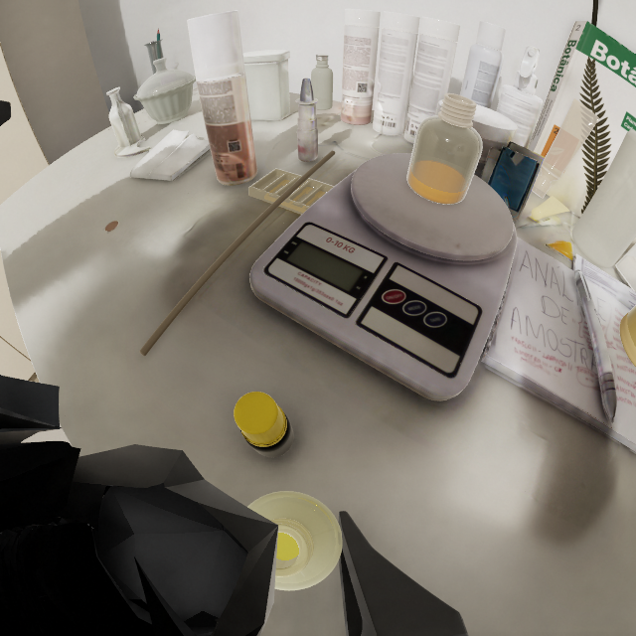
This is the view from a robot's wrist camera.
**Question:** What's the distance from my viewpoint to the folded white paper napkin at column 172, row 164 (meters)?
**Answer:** 0.331

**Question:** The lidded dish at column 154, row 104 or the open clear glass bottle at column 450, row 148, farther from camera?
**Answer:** lidded dish

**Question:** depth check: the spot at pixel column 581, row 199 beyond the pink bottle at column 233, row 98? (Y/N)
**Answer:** Y

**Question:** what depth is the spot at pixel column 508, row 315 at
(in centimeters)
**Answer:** 20.5

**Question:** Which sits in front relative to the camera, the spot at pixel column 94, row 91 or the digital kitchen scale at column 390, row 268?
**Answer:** digital kitchen scale at column 390, row 268

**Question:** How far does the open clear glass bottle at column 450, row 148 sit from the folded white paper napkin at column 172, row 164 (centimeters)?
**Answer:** 32.4

